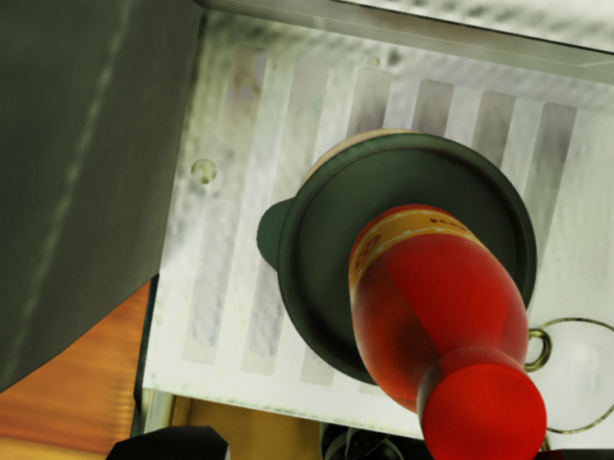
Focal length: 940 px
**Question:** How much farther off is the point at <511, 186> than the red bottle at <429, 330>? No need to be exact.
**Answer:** 7 centimetres

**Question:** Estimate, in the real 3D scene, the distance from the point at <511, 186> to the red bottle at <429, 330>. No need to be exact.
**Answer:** 8 centimetres

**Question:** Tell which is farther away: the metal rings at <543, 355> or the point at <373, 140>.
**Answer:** the metal rings at <543, 355>

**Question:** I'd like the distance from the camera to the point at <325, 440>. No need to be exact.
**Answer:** 35 centimetres

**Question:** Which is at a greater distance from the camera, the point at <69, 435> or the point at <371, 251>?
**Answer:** the point at <69, 435>

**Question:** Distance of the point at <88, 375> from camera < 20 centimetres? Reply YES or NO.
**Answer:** NO

